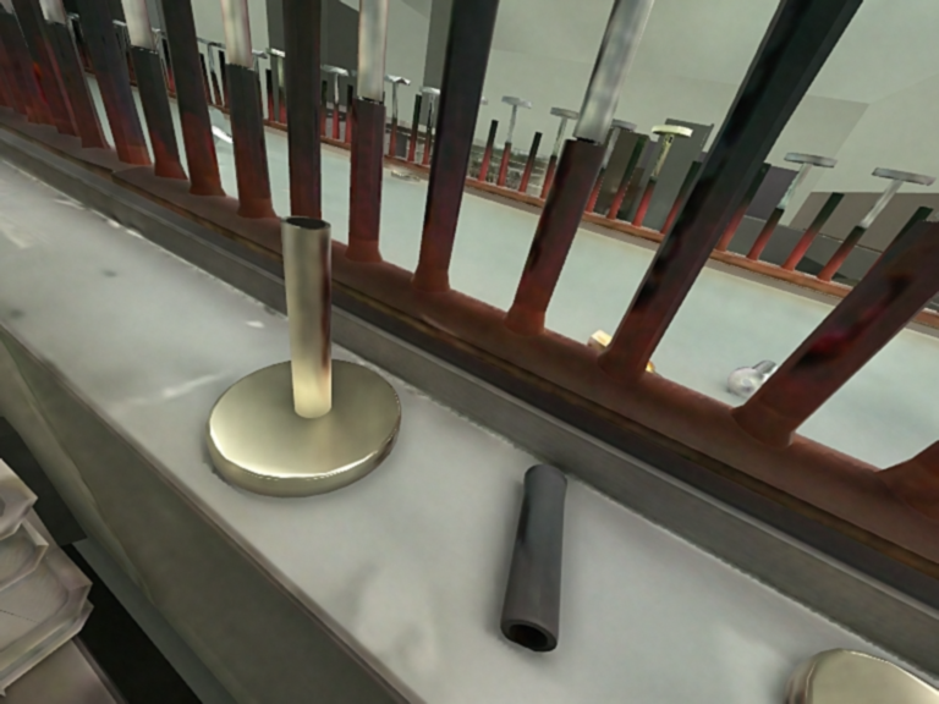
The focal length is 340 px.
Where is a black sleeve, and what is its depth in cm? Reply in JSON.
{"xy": [531, 615], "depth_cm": 8.0}
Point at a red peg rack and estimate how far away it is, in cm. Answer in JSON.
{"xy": [750, 259], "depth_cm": 61.1}
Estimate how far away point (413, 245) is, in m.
0.362
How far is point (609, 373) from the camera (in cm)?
15.0
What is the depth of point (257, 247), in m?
0.210
